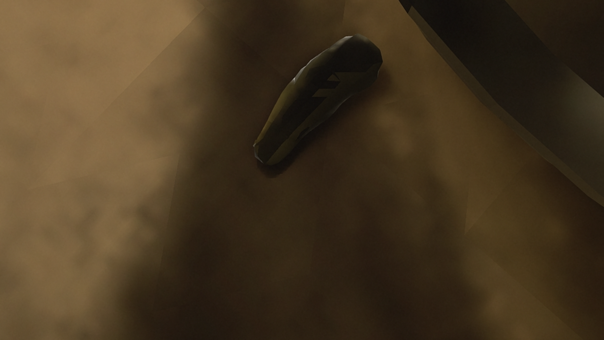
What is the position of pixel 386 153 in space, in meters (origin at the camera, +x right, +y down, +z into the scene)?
(0.025, -0.005, 0.127)

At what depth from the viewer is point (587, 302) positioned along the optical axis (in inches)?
4.77

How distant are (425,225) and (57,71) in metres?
0.119

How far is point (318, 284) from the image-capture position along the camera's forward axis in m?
0.122

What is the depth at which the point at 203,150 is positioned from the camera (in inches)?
5.01

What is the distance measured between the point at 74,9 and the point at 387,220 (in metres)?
0.115

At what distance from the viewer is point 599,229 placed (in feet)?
0.405

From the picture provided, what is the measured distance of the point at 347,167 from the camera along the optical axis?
0.126 meters

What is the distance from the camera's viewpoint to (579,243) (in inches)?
4.85

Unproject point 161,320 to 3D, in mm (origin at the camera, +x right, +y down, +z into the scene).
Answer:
(-40, 42, 121)

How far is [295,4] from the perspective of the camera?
0.435 feet

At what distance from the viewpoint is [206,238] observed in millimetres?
124

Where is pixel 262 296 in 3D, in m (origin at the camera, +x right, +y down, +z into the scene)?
(-0.011, 0.036, 0.122)

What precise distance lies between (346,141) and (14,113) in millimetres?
100

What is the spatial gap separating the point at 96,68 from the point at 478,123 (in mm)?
116

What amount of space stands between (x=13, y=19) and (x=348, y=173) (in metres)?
0.113

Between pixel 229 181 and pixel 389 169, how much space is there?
47 millimetres

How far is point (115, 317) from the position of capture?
121mm
